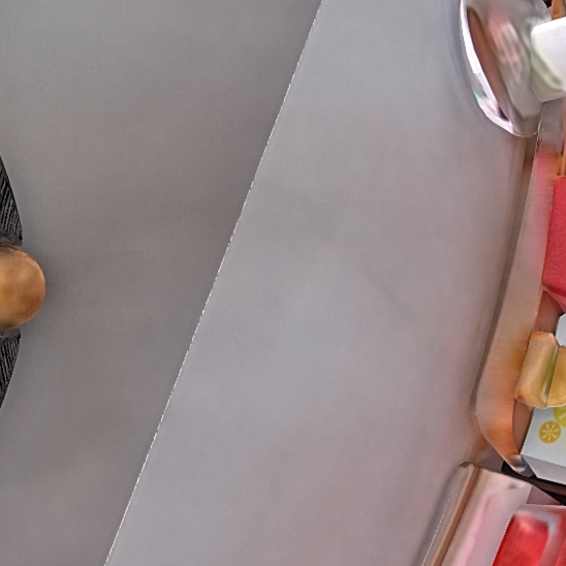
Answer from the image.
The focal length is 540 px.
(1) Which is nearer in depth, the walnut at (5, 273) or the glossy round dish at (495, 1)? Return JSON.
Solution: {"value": "walnut"}
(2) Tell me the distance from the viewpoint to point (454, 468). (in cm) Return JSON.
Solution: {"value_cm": 40.7}
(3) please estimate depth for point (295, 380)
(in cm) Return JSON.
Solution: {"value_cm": 29.0}
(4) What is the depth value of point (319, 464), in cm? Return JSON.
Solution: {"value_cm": 30.5}
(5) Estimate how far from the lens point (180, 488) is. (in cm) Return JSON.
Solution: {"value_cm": 24.4}
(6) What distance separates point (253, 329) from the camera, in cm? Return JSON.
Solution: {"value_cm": 27.0}
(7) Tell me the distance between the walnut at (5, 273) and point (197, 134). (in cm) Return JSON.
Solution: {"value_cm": 11.9}
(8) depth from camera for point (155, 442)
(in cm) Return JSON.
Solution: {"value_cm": 23.5}
